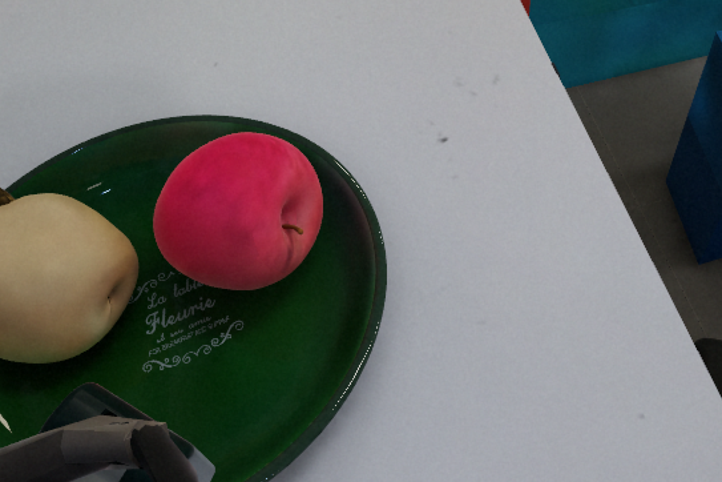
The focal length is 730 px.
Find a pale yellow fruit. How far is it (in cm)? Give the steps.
Location: (84, 280)
Edges: (46, 193), (46, 363)
Size in pixels = 363 - 193 = 170 px
Real size ≈ 8.0 cm
Distance from the camera = focal length * real size / size in pixels = 730 * 8.0 / 170 = 34.4 cm
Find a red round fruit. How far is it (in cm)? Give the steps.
Location: (249, 184)
Edges: (204, 283), (277, 137)
Size in pixels = sqrt((277 - 204)^2 + (283 - 137)^2) = 163 px
Real size ≈ 7.7 cm
Distance from the camera = focal length * real size / size in pixels = 730 * 7.7 / 163 = 34.5 cm
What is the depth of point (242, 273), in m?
0.335
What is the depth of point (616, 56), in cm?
120.6
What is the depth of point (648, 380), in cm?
35.5
